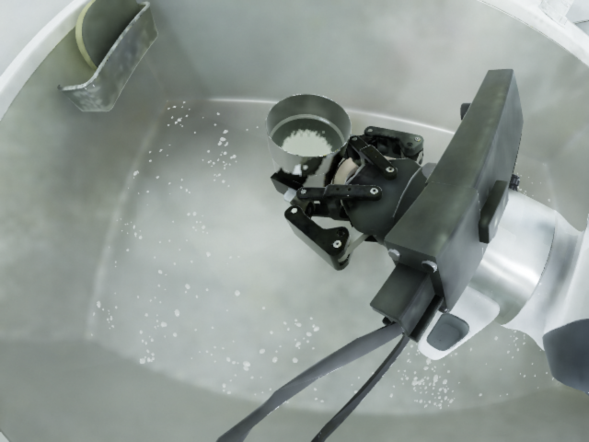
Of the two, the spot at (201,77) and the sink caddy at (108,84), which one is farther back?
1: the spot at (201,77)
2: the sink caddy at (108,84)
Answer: 1
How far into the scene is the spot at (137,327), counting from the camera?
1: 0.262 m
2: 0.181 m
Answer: 1
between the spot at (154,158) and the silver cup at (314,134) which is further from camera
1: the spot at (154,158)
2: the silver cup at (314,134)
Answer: 1
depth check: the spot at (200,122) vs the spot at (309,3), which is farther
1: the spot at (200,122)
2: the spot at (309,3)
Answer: 1
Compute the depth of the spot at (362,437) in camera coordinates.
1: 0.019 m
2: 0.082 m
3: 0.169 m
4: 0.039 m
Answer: 3
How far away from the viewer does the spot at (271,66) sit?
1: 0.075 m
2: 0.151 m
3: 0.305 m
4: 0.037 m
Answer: 3
